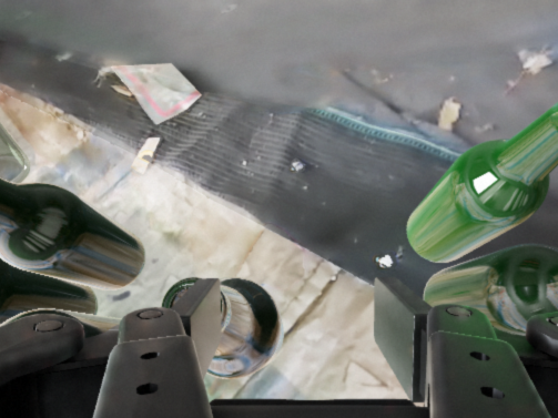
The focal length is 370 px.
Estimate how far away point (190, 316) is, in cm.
8.7
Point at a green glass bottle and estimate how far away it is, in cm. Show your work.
Pixel: (36, 226)
Endpoints: (21, 269), (45, 183)
Span in pixels = √((45 − 21)² + (269 − 183)²) = 89 px
True span ≈ 6.7 cm
Depth = focal length × true span / span in pixels = 370 × 6.7 / 89 = 27.9 cm
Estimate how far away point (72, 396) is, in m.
0.07
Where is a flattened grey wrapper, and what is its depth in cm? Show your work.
Pixel: (158, 83)
Endpoints: (136, 97), (176, 67)
Span in pixels = √((176 − 136)² + (97 − 67)²) = 50 px
True span ≈ 6.6 cm
Depth = focal length × true span / span in pixels = 370 × 6.6 / 50 = 48.8 cm
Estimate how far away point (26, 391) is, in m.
0.07
